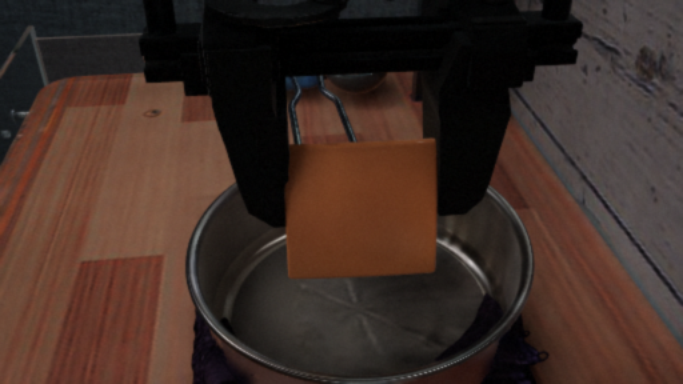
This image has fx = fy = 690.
which nearer point (55,190) vs point (527,244) - Point (527,244).
nearer of point (455,32) and point (422,276) - Point (455,32).
point (527,244) distance from point (55,190) - 20.9 centimeters.
